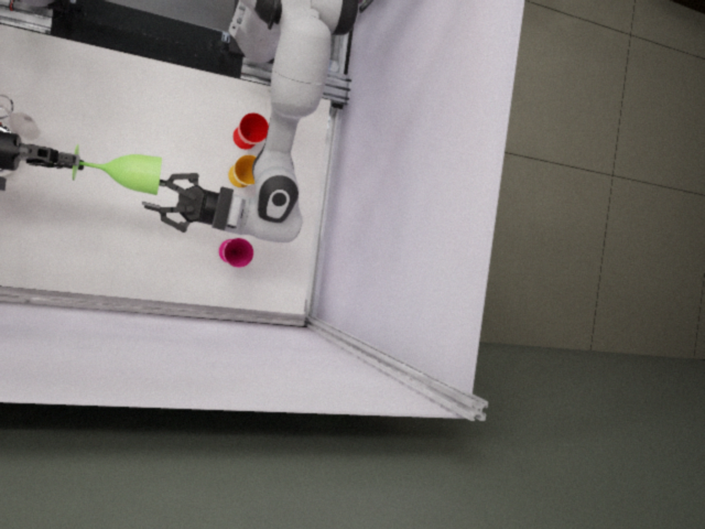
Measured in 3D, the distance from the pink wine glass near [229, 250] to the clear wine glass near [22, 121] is 0.6 metres.
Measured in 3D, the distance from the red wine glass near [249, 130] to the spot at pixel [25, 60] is 0.6 metres.
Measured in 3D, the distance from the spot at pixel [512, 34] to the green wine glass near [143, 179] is 0.8 metres.
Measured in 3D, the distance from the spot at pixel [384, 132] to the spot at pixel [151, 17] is 0.8 metres.
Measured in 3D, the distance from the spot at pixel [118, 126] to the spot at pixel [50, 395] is 1.1 metres.
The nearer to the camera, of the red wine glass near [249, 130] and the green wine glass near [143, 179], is the green wine glass.
